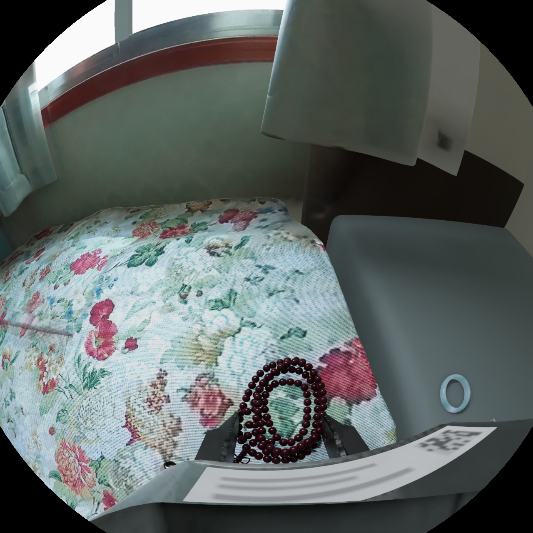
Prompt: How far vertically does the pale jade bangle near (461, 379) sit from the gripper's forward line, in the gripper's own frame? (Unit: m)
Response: 0.082 m down

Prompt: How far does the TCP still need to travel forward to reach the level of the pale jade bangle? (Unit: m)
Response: ~0.116 m

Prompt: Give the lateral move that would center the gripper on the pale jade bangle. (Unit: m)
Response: 0.335 m right

